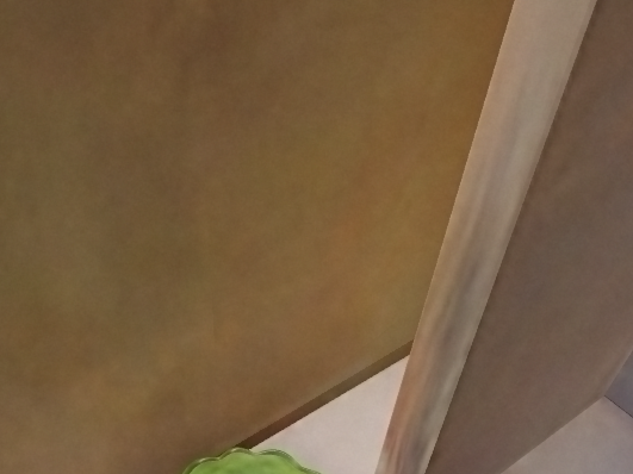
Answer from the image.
Can you tell me which is farther away, pixel (147, 88) or pixel (389, 219)?
Answer: My answer is pixel (389, 219).
Estimate how far from the lens pixel (81, 160) is. (in centimeters)
Answer: 8.9 cm from the camera.
I want to know how far pixel (413, 131) is from the camera. (in centimeters)
Answer: 13.7 cm from the camera.
